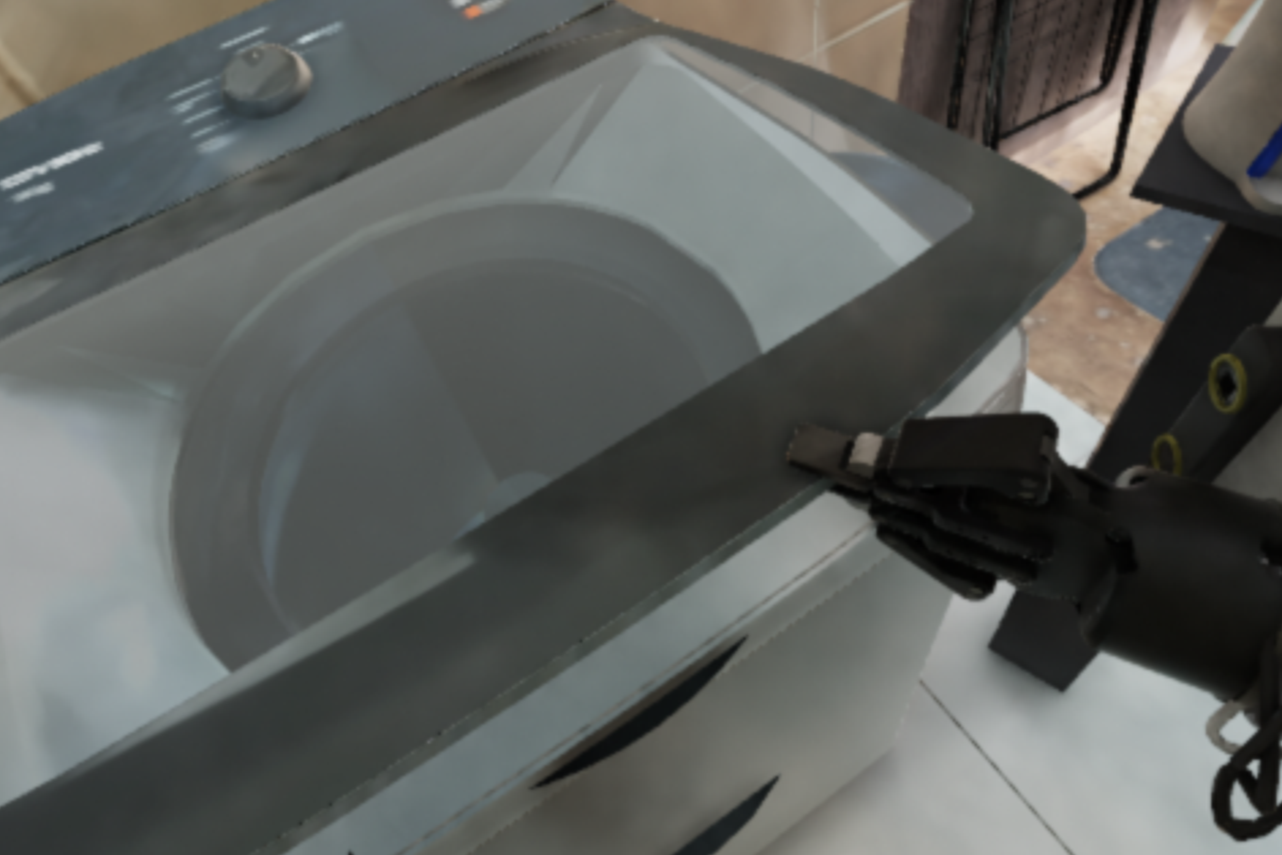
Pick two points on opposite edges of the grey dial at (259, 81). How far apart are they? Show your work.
True size ≈ 7.5 cm
Edge pixels: (221, 81), (309, 81)
Size in the image = 309 - 221 = 88 px
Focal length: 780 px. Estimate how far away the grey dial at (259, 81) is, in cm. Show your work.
Distance = focal length · true size / size in the image = 780 · 7.5 / 88 = 66.5 cm
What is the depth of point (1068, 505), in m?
0.288
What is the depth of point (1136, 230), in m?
1.754
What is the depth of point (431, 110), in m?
0.657
